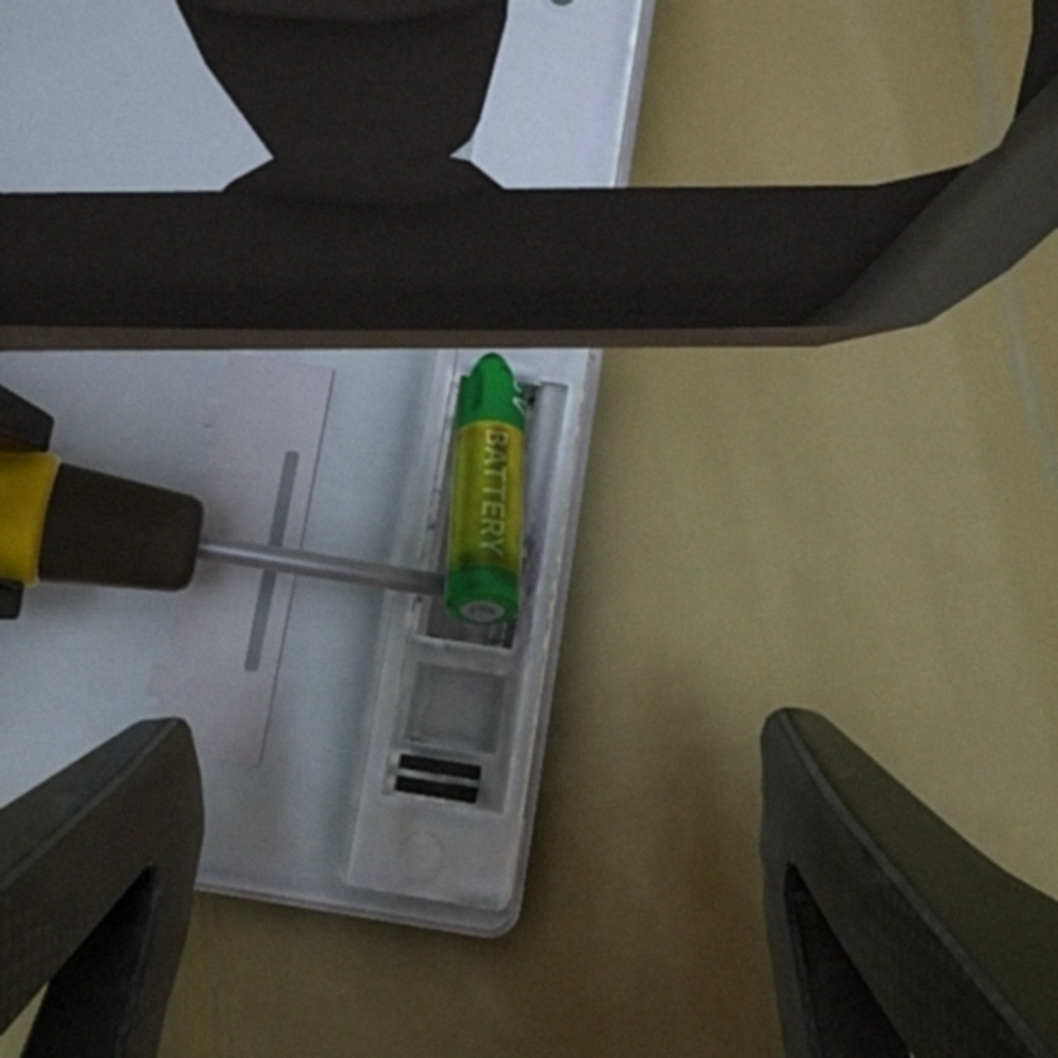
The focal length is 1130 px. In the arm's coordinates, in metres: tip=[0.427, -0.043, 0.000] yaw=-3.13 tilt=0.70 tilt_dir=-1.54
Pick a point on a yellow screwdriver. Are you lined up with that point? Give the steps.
Yellow screwdriver: at (70, 516)
Where the gripper would land if it went straight down: (499, 744)
Gap right in the picture ≈ -0.052 m
Gap up in the picture ≈ 0.028 m
Picture right, in the arm's axes = (cos(yaw), sin(yaw)) = (cos(-3.13), sin(-3.13)) = (-1.000, -0.012)
Picture up, in the arm's axes = (-sin(yaw), cos(yaw)) = (0.012, -1.000)
Move = gap right × picture right + gap up × picture up = -0.052 × (-1.000, -0.012) + 0.028 × (0.012, -1.000) = (0.052, -0.027) m
New position = tip + move = (0.427, -0.043) + (0.052, -0.027) = (0.479, -0.070) m
Distance to move = √(0.052² + (-0.027)²) = 0.059 m
Lined up (within 0.02 m)? 0.059 ≥ 0.02, so no
